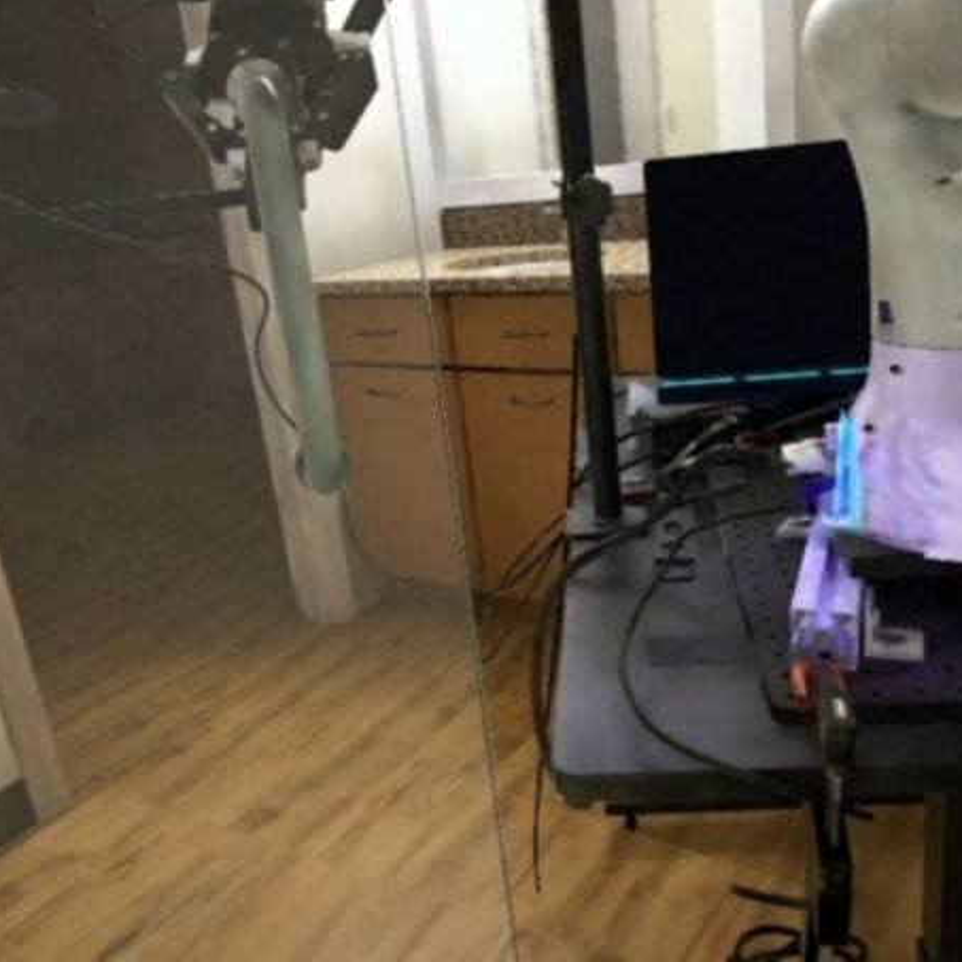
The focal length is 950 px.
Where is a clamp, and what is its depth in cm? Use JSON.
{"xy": [835, 861], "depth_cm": 52.5}
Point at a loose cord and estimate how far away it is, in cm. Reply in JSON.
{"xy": [765, 782], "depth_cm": 53.8}
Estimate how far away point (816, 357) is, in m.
1.147
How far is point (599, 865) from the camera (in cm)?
152.2
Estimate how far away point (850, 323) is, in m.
1.133
